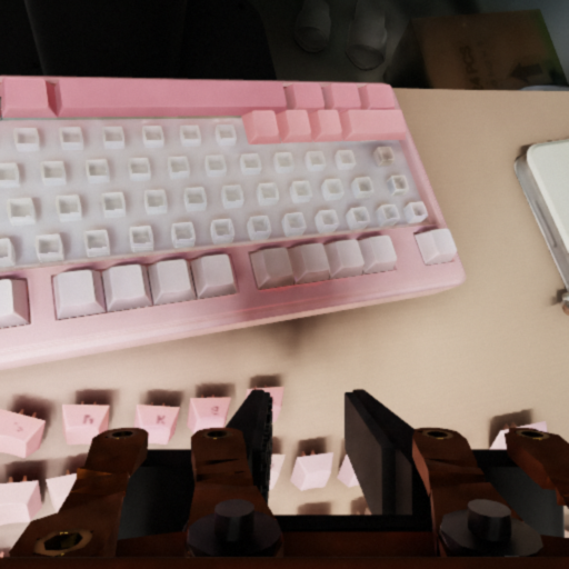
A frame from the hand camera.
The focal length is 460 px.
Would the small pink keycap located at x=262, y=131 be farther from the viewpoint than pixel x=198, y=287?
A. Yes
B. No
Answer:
A. Yes
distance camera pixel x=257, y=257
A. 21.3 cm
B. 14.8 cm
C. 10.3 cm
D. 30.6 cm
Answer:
A. 21.3 cm
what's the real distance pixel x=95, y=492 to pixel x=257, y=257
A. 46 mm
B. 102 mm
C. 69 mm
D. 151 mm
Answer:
D. 151 mm
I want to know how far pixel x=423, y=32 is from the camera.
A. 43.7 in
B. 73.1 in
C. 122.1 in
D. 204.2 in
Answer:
A. 43.7 in
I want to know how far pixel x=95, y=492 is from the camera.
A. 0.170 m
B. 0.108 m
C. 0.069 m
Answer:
C. 0.069 m
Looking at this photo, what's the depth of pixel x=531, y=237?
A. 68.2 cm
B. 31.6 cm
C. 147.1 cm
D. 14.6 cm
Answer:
B. 31.6 cm
